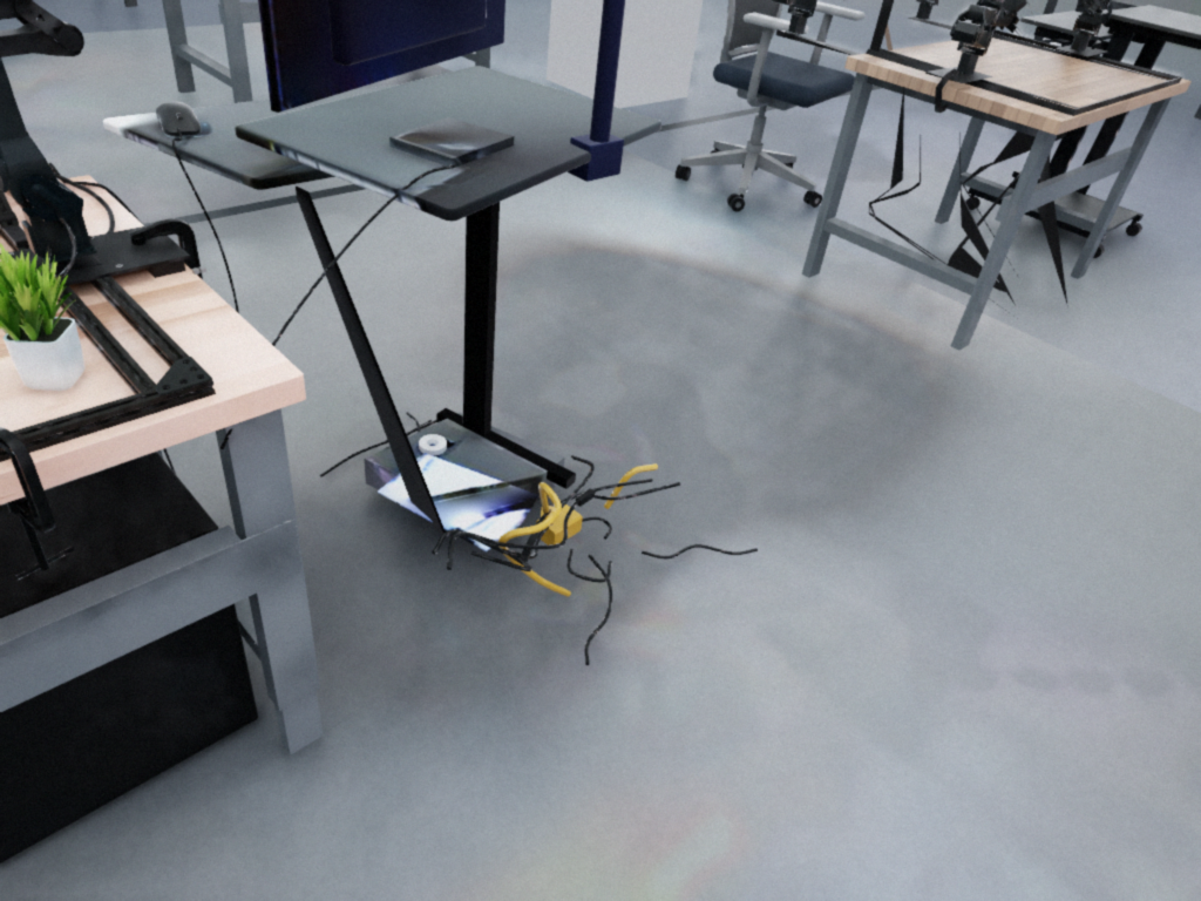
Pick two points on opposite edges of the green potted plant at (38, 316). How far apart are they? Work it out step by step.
Actual span ~ 14.3 cm
Edge pixels: (31, 264), (48, 390)
Span in the image = sqrt((48 - 31)**2 + (390 - 264)**2) = 127 px
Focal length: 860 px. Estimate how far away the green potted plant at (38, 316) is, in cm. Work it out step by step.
Depth = focal length * actual span / span in the image = 860 * 14.3 / 127 = 96.8 cm
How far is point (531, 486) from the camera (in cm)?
209.4
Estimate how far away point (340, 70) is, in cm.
112.2
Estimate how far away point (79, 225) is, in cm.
117.2
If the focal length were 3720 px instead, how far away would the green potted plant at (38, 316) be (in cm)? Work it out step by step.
Depth = focal length * actual span / span in the image = 3720 * 14.3 / 127 = 418.9 cm
